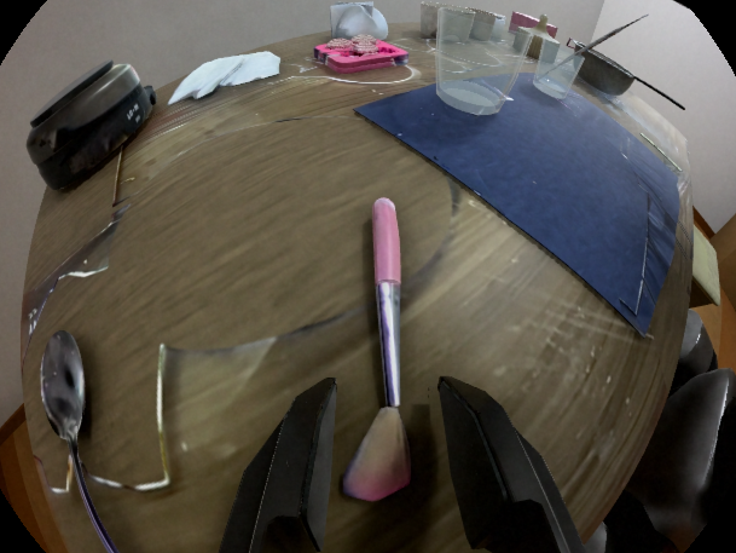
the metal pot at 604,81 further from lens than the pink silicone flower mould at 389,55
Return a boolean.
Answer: true
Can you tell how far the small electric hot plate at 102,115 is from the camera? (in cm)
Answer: Somewhere near 14.5 cm.
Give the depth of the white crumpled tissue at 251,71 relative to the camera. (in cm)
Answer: 23.3 cm or so.
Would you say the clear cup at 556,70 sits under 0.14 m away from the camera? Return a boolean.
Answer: false
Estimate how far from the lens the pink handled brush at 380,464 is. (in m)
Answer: Approximately 0.080 m.
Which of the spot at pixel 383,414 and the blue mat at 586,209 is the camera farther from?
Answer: The blue mat at 586,209 lies farther out.
